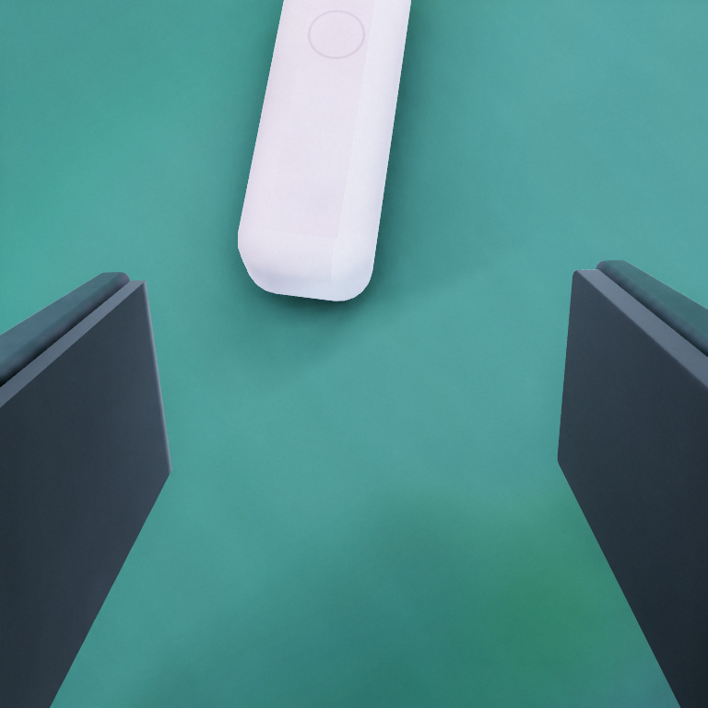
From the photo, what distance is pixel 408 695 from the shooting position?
149 millimetres

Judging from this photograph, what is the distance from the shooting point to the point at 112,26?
193 millimetres

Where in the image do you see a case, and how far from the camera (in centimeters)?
[345, 157], 15.3 centimeters

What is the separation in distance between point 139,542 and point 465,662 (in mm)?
76

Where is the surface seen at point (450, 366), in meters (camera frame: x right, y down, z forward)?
(0.023, 0.003, 0.167)

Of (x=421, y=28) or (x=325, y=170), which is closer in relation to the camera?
(x=325, y=170)

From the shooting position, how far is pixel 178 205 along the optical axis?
7.04 inches

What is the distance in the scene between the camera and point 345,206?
0.15 meters

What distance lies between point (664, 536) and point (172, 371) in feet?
0.42

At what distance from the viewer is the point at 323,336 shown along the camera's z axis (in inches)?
6.66

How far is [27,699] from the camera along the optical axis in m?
0.06

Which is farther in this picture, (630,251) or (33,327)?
(630,251)

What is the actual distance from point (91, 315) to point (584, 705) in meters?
0.13

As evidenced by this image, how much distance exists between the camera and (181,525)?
15.8cm

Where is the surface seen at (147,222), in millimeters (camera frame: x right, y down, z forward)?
(-52, -33, 178)

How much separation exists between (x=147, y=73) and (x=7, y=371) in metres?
0.15

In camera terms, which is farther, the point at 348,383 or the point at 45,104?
the point at 45,104

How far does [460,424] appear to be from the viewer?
0.16 m
